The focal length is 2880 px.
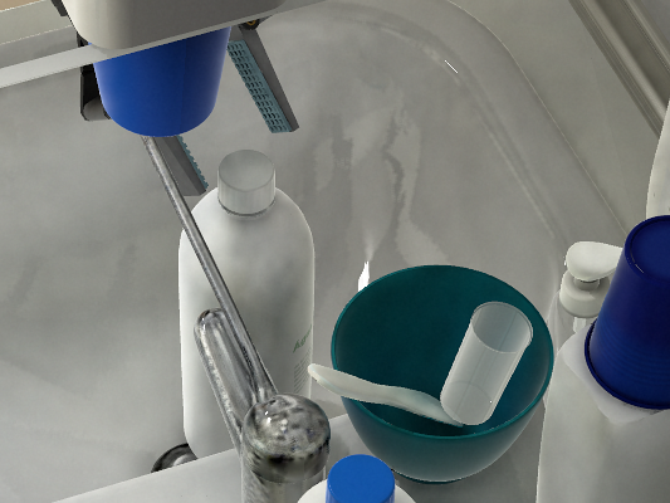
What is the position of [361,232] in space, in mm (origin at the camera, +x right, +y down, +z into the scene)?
(17, -13, 1896)

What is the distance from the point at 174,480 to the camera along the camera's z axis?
1.635 meters

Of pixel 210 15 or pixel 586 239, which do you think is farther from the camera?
pixel 586 239

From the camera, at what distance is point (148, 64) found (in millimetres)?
1077

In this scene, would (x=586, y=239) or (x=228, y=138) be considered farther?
(x=228, y=138)

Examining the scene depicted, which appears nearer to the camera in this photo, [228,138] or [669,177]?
[669,177]

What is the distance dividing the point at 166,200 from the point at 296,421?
15.14 inches

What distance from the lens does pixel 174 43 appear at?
1067 mm

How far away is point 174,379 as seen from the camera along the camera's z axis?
185.7 cm

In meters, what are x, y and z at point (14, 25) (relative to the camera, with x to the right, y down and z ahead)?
(-0.210, -0.148, 1.886)

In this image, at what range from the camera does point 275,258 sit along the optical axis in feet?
5.454

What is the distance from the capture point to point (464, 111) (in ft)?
6.058

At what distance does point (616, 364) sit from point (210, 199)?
0.328 metres

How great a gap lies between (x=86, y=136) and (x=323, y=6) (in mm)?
177

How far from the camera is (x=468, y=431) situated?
1.655 m

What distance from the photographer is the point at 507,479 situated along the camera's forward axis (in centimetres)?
164.4

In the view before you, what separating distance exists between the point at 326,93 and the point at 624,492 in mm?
503
